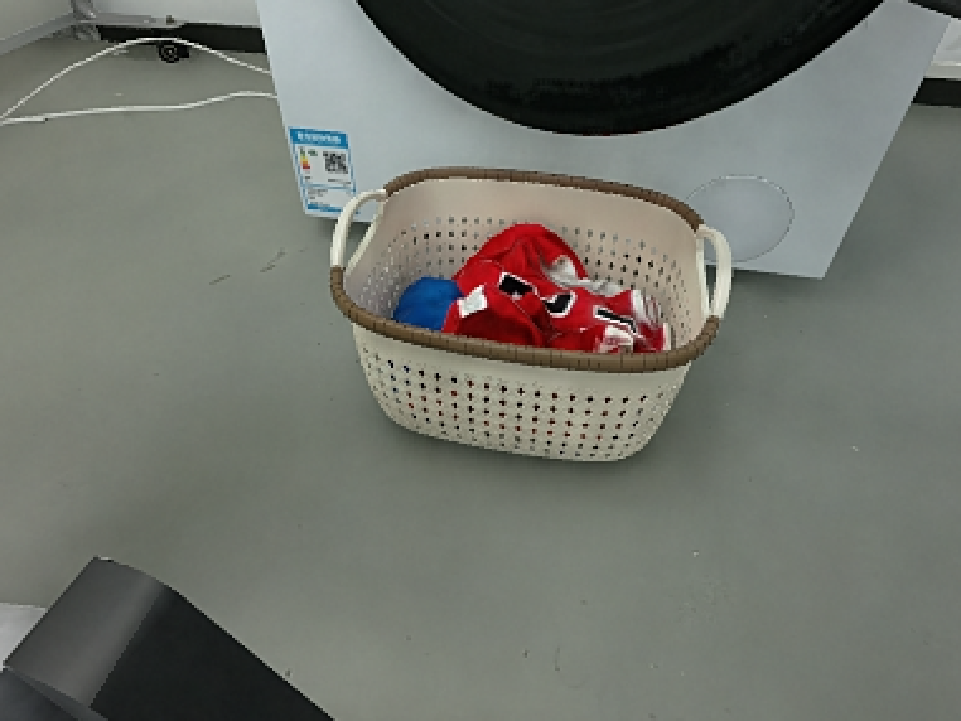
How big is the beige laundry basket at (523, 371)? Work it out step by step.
True size ≈ 27.1 cm
Edge pixels: (331, 284), (713, 338)
Apparent size = √((713 - 331)² + (338 - 284)²) = 386 px
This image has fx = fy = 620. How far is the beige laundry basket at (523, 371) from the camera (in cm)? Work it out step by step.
Distance = focal length × true size / apparent size = 620 × 27.1 / 386 = 43.5 cm
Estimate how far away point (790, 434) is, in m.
0.54
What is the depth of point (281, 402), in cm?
56.9
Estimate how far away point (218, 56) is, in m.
1.25
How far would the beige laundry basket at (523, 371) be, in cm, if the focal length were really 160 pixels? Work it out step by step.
Distance = focal length × true size / apparent size = 160 × 27.1 / 386 = 11.2 cm
